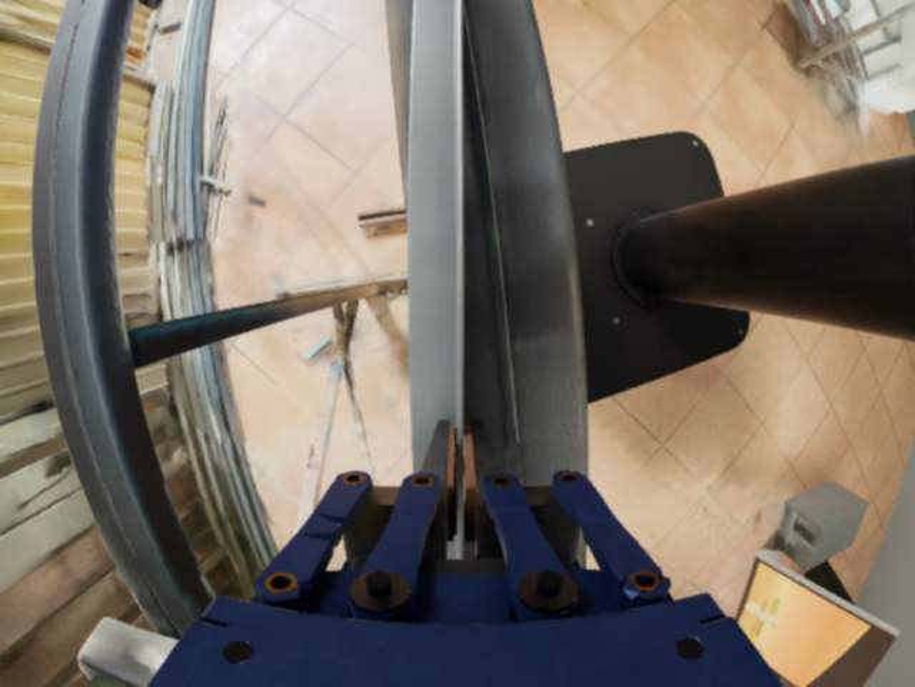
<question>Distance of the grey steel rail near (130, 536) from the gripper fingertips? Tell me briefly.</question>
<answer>Around 228 mm, I'd say.</answer>
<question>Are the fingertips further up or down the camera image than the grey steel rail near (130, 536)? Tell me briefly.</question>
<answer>In the camera image, the fingertips appear further up.</answer>
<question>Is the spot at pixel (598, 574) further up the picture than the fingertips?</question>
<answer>No.</answer>
